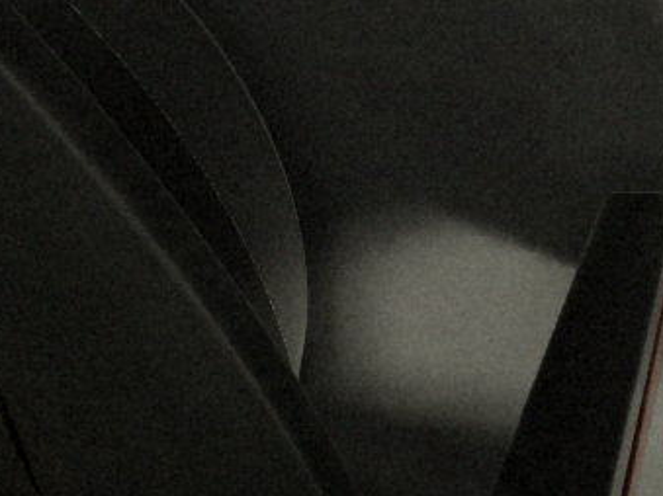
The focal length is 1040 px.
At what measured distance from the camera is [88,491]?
7.3 cm

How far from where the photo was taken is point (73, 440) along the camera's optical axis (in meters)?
0.071

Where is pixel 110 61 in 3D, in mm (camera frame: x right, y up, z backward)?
(-20, 17, -99)

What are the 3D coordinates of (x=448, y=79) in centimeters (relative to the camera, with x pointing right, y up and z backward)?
(1.7, 2.5, -15.1)

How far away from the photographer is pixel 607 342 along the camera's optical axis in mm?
101

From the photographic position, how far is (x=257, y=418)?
0.213 ft

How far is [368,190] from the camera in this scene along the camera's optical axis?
164mm

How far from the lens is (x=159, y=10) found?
127 mm

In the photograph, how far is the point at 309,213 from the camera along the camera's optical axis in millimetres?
170

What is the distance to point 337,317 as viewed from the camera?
178mm

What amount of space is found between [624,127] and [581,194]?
12 mm

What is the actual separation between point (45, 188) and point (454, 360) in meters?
0.122

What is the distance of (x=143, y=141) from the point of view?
9.6cm

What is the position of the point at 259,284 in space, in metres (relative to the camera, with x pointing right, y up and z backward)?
(-0.007, -0.004, -0.107)
